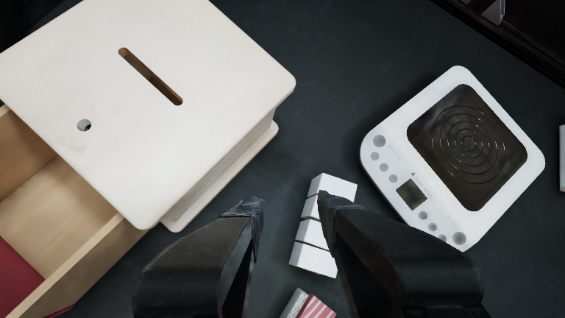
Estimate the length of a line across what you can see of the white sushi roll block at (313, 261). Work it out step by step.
Actual size ≈ 2.0 cm
Opposite edges: (311, 271), (318, 248)
Size in pixels = √((318 − 311)² + (271 − 248)²) = 24 px
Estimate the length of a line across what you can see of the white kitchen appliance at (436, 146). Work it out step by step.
Actual size ≈ 15.4 cm
Opposite edges: (401, 106), (500, 217)
Size in pixels = √((500 − 401)² + (217 − 106)²) = 149 px
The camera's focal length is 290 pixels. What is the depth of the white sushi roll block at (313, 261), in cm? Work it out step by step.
Distance = focal length × actual size / size in pixels = 290 × 2.0 / 24 = 24.2 cm
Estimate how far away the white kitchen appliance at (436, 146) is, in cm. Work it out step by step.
Distance = focal length × actual size / size in pixels = 290 × 15.4 / 149 = 30.0 cm
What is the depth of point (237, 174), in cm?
30.6
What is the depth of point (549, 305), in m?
0.33
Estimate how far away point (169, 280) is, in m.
0.07
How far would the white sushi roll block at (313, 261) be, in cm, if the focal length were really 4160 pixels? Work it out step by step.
Distance = focal length × actual size / size in pixels = 4160 × 2.0 / 24 = 346.7 cm
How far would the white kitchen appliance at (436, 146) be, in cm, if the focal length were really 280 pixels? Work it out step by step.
Distance = focal length × actual size / size in pixels = 280 × 15.4 / 149 = 28.9 cm
